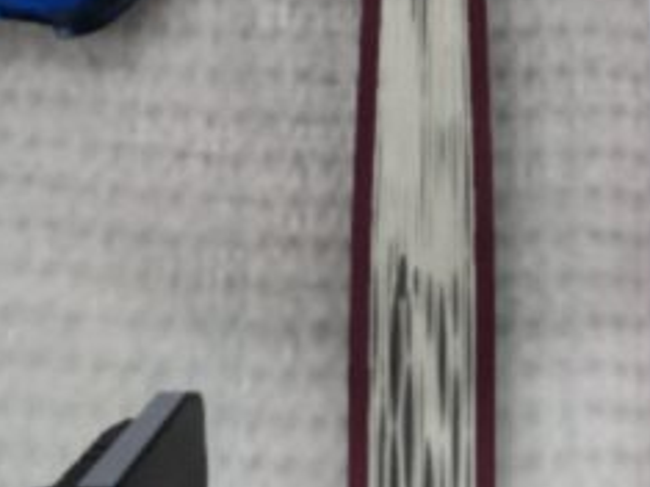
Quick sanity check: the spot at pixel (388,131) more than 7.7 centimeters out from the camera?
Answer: Yep
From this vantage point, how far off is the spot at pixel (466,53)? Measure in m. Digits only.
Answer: 0.190
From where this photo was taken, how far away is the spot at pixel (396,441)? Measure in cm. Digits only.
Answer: 18.4
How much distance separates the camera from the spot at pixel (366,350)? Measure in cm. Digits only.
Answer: 18.5
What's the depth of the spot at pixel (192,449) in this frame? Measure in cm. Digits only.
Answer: 14.4
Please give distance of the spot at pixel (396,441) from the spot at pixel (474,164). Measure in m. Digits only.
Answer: 0.067
